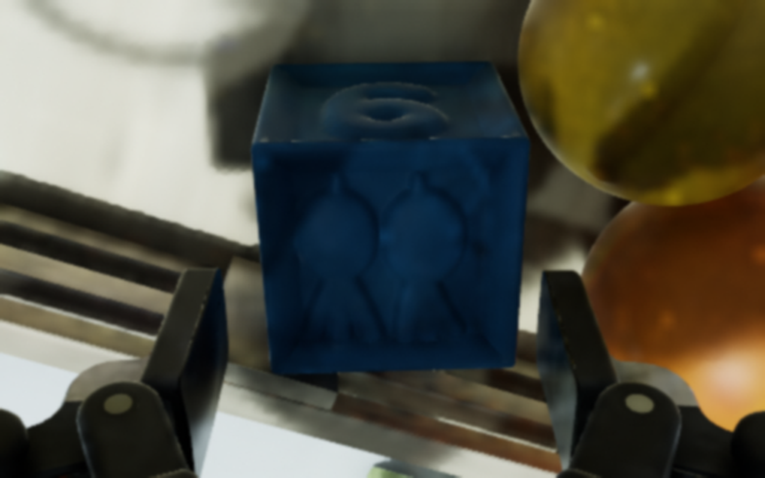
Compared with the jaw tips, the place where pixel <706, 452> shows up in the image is lower.
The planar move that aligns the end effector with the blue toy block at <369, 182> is 0.2 cm to the left and 1.9 cm up.
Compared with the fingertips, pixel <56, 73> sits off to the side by 7.8 cm to the left.
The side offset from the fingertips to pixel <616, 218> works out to 5.7 cm to the right.
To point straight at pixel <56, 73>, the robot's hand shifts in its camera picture up.
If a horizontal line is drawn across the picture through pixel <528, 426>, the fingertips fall above it.
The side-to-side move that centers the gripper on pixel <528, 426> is 3.9 cm to the right.
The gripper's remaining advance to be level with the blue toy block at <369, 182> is 1.1 cm.
